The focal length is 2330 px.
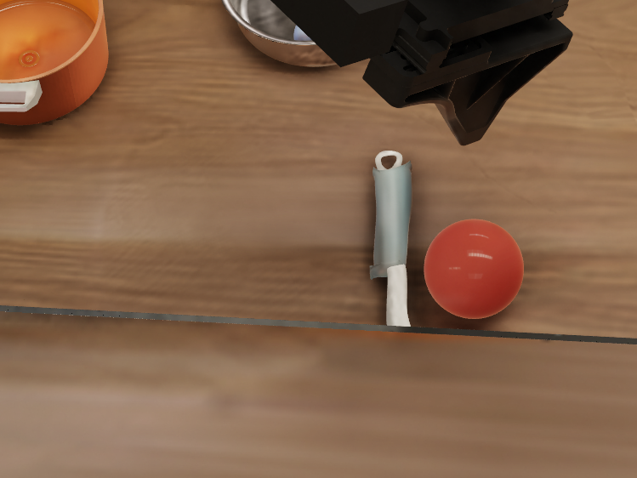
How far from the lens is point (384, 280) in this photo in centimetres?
109.4

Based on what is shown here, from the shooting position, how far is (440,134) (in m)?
1.138

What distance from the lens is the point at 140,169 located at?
3.739ft

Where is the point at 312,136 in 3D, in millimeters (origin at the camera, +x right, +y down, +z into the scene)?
(-3, -50, 1143)

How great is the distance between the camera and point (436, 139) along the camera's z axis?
1.137 m

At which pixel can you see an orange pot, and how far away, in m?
(14, 48), 1.182 m

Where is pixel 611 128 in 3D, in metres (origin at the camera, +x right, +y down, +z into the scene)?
(0.143, -0.054, 1.133)

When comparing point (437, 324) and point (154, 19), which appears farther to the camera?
point (154, 19)

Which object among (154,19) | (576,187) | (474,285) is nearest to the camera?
(474,285)

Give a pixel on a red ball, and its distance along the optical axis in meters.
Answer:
[483, 286], 1.045 meters

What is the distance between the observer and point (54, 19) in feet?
3.906

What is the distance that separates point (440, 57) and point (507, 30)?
0.063 meters

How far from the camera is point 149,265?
110.8cm

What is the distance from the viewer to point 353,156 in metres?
1.135

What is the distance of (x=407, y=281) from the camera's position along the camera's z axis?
3.583 ft

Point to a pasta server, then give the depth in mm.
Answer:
[394,265], 1086 mm

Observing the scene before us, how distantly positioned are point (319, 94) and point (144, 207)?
0.106 m

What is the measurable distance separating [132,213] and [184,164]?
0.037 m

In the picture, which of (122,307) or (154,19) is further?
(154,19)

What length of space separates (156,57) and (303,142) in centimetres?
9.4
